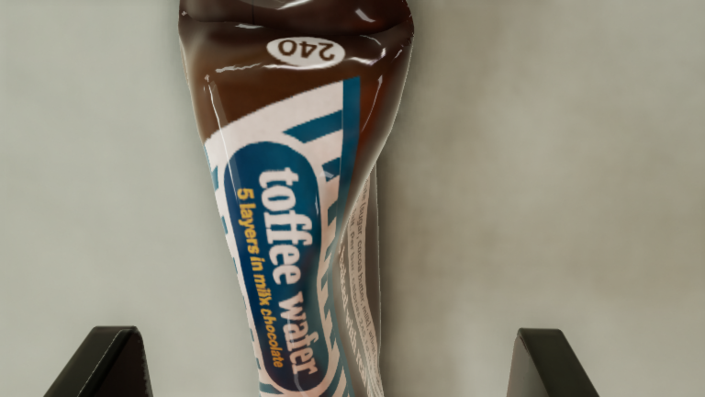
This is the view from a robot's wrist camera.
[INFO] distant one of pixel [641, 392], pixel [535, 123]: pixel [641, 392]
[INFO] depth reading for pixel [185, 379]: 13 cm
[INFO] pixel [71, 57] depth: 10 cm
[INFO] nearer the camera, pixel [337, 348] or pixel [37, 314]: pixel [337, 348]
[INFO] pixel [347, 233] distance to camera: 10 cm
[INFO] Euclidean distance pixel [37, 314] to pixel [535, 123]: 12 cm
